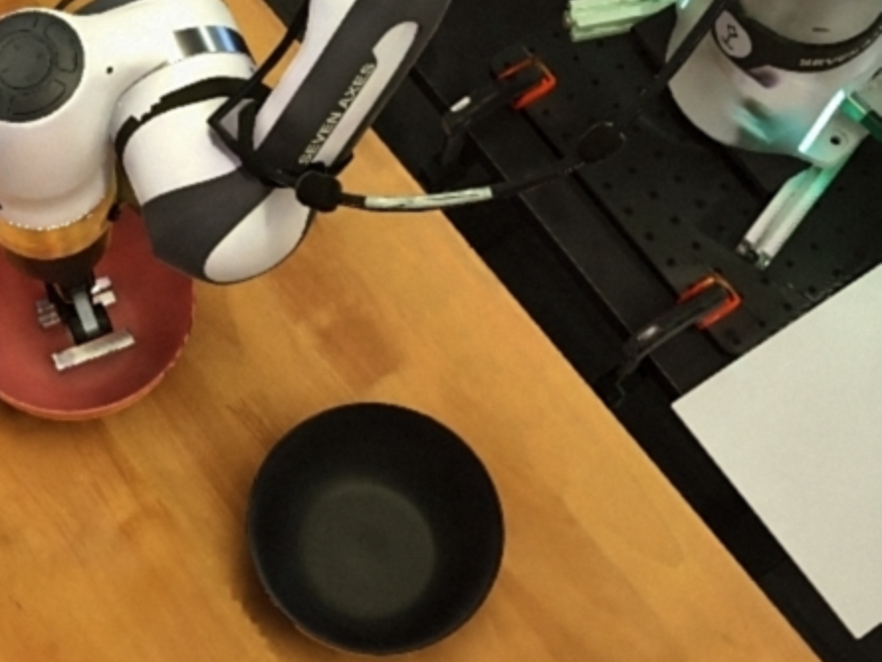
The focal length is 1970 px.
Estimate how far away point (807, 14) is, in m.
1.36
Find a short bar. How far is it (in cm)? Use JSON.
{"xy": [98, 349], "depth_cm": 139.9}
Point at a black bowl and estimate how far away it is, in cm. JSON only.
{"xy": [423, 524], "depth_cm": 136.1}
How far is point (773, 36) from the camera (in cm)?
139.2
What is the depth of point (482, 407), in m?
1.41
